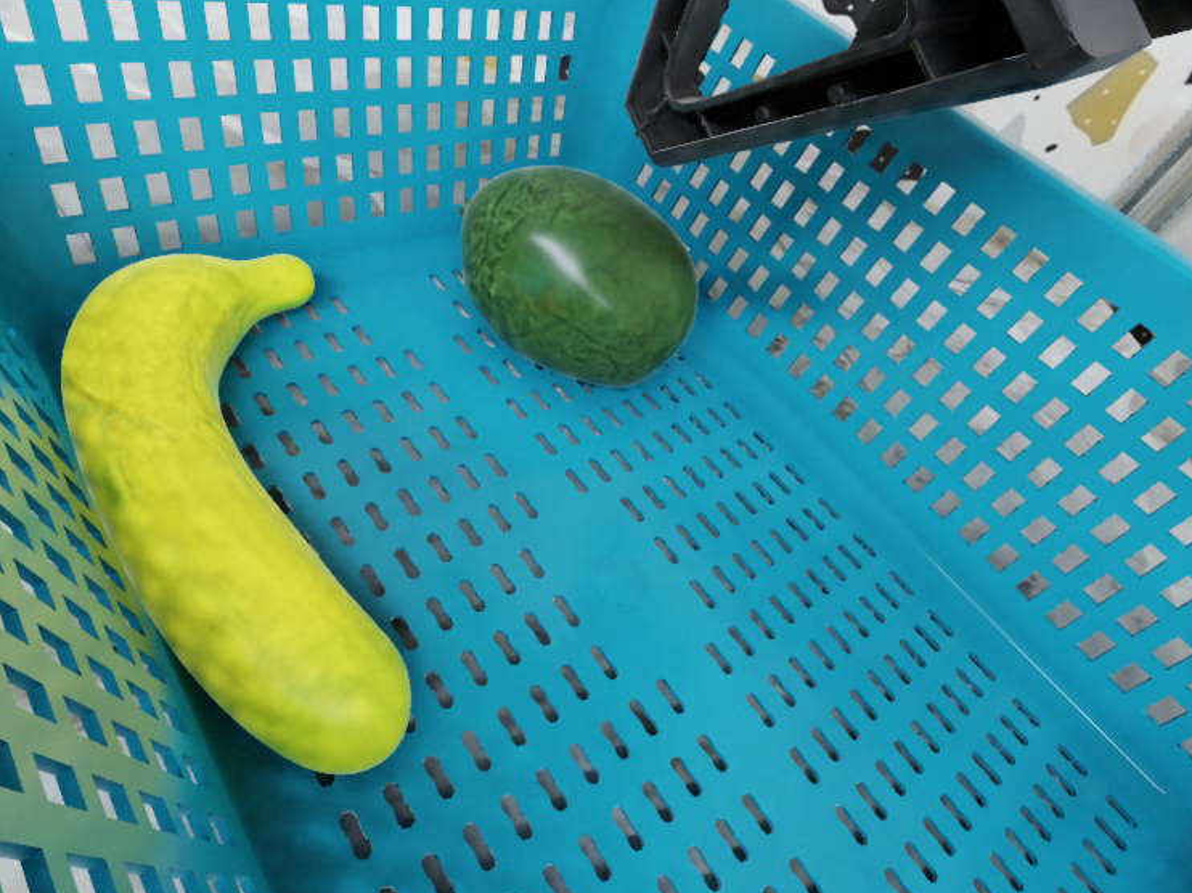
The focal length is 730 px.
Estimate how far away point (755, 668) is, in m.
0.186
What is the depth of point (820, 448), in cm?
25.0
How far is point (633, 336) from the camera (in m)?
0.211
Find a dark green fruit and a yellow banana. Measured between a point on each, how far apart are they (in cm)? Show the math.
Dark green fruit: pixel (579, 296), depth ≈ 20.3 cm
Yellow banana: pixel (201, 575), depth ≈ 13.4 cm
Offset across the image ≈ 9.2 cm
Depth offset = 20.3 - 13.4 = 6.9 cm
Straight-line distance = sqrt(offset across the image^2 + depth offset^2) = sqrt(9.2^2 + 6.9^2) = 11.5 cm
